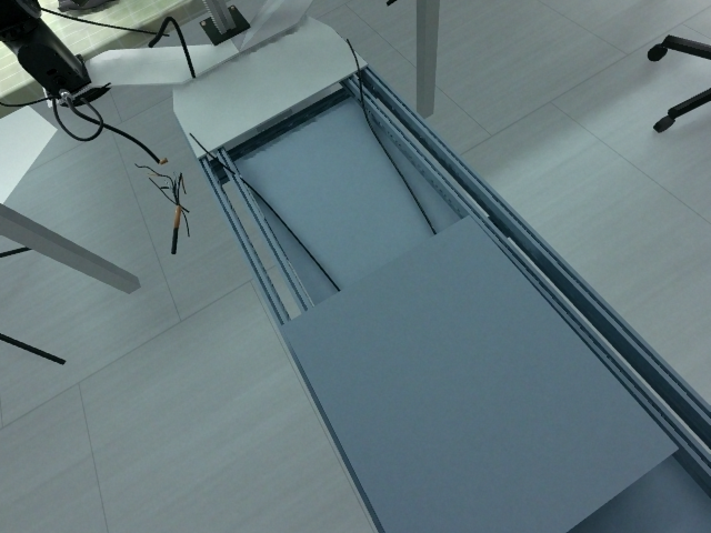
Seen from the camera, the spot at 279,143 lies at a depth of 57.4 cm.
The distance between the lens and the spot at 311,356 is 34.3 cm.
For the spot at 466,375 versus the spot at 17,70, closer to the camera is the spot at 466,375.
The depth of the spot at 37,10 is 56.1 cm.
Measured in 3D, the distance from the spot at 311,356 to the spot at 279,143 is 37.4 cm.
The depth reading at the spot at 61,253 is 105.5 cm.
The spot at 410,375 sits 32.6 cm from the camera.
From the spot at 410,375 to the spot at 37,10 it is 78.0 cm.
